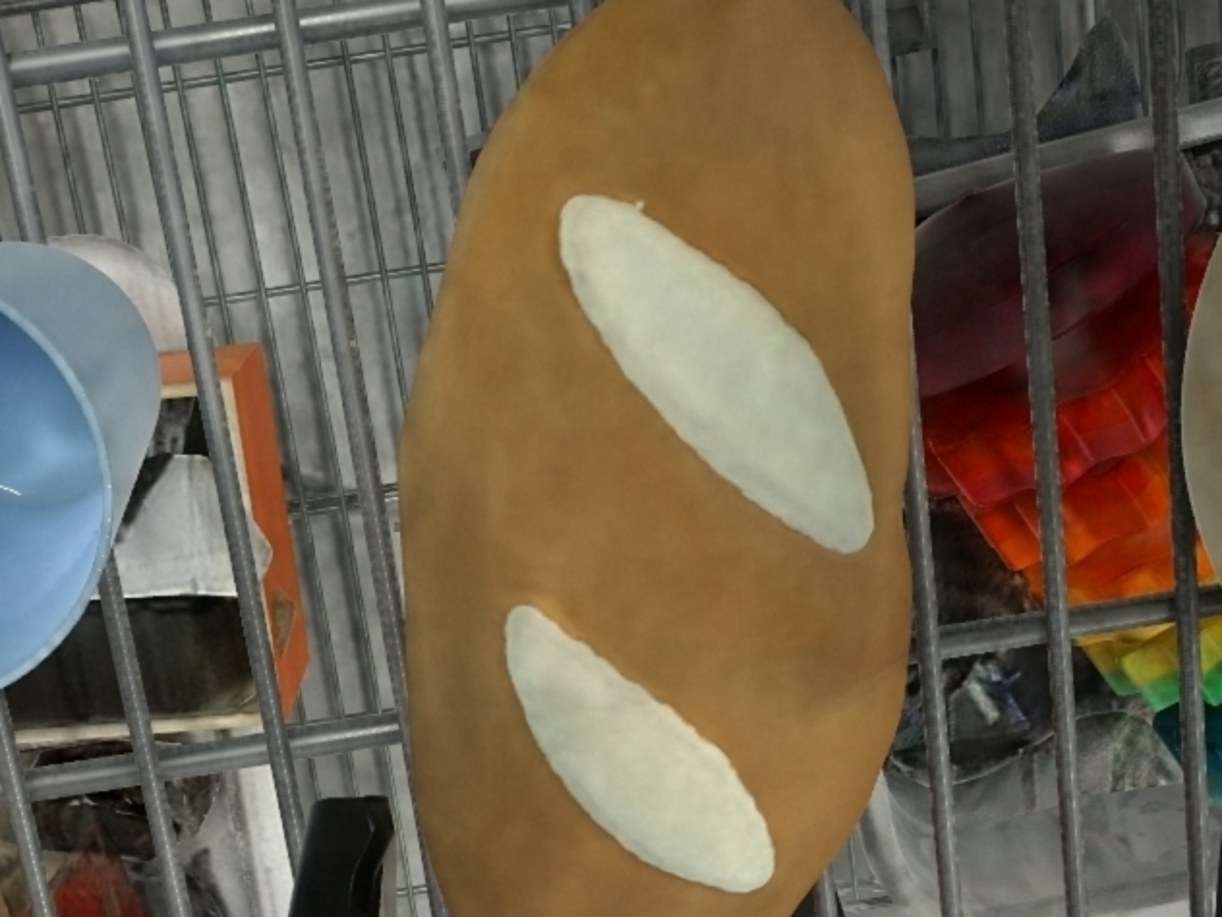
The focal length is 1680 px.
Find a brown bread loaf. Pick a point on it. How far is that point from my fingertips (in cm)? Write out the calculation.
Where the fingertips would meet: pixel (784, 823), depth: about 17.0 cm
Brown bread loaf: pixel (735, 136), depth: about 18.5 cm
Forward = object depth - fingertip depth = 18.5 - 17.0 = 1.5 cm
Right of the fingertips: about -0.3 cm
Down from the fingertips: about -7.3 cm
Straight-line distance = sqrt(forward^2 + right^2 + down^2) = sqrt(1.5^2 + (-0.3)^2 + (-7.3)^2) = 7.5 cm
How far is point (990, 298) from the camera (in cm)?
59.7
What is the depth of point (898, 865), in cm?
76.3
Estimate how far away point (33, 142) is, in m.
0.932
